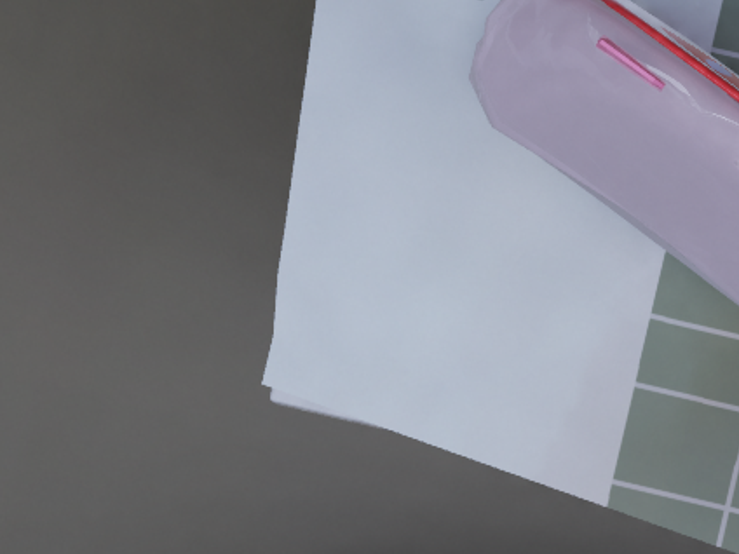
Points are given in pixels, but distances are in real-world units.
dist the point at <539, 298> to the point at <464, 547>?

2.5 ft

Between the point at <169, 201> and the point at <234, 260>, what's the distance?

0.2 ft

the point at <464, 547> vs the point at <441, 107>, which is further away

the point at <464, 547>

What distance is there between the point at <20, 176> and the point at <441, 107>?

2.7 ft

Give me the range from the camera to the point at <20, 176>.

8.8 ft

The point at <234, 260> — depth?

8.7 ft

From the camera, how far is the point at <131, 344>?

8.7 ft

